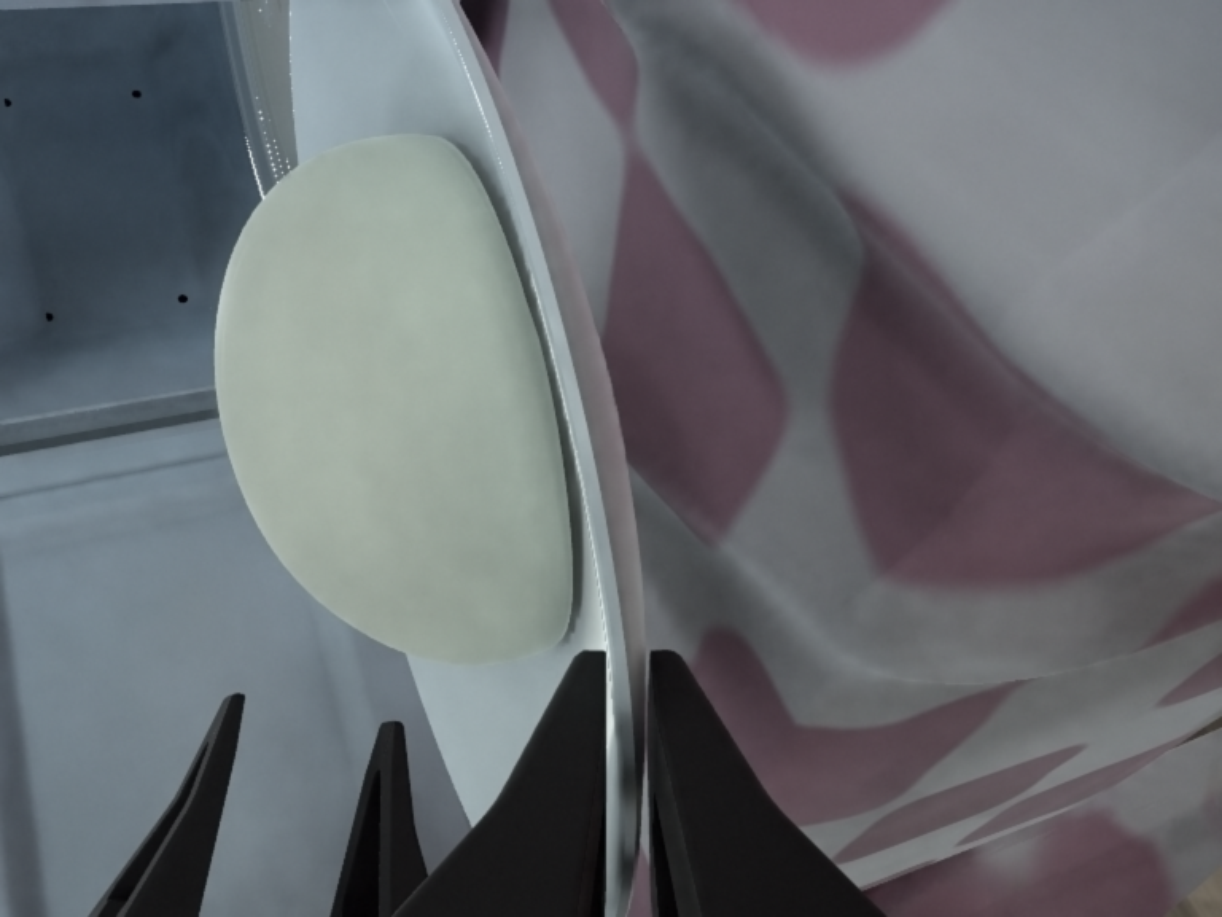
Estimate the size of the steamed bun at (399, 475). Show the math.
Physical span ≈ 7.0 cm
Edges: (334, 148), (436, 662)
Apparent span = sqrt((436 - 334)^2 + (662 - 148)^2) = 524 px
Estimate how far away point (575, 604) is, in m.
0.147
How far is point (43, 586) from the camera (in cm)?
47.3
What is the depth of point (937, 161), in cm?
13.8
